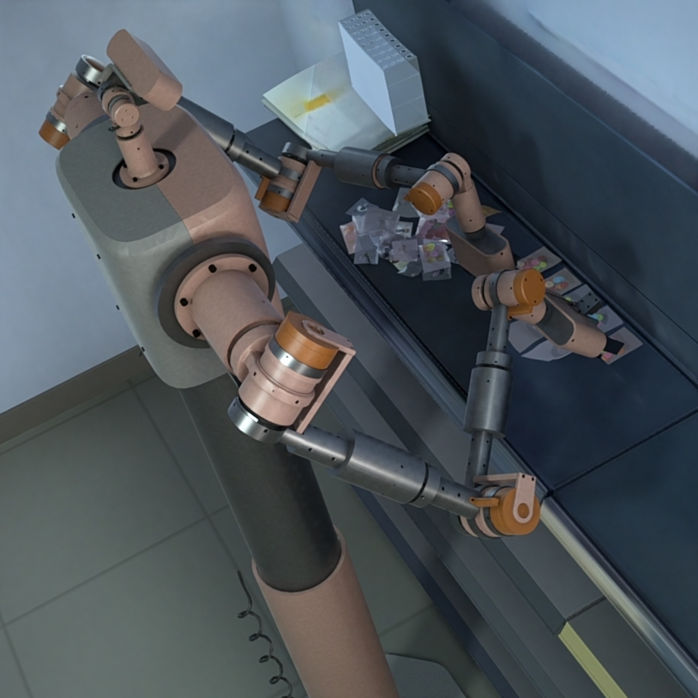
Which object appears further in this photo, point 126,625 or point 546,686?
point 126,625

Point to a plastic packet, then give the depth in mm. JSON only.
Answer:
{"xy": [385, 222], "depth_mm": 2495}

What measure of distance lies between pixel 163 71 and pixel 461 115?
929 mm

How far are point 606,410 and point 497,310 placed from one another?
1.026 feet

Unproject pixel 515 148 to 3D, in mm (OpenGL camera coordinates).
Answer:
(291, 351, -2338)

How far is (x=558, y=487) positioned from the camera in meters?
2.02

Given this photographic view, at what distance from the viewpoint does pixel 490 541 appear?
2409 millimetres

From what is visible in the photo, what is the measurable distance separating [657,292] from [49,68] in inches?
74.23

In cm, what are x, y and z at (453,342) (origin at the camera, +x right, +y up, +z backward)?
(17.8, 1.1, -227.3)

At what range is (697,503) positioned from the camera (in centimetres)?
194.5

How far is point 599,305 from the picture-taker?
6.820 ft

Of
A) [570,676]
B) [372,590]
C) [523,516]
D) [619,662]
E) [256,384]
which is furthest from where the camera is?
[372,590]

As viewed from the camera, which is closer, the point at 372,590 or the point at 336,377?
the point at 336,377

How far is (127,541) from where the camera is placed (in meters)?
3.62

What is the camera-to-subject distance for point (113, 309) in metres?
3.90

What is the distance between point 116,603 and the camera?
11.435 feet

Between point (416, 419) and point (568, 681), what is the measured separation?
57.7 centimetres

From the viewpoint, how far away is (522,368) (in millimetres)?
2200

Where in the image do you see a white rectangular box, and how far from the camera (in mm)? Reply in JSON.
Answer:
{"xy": [381, 64], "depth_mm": 2528}
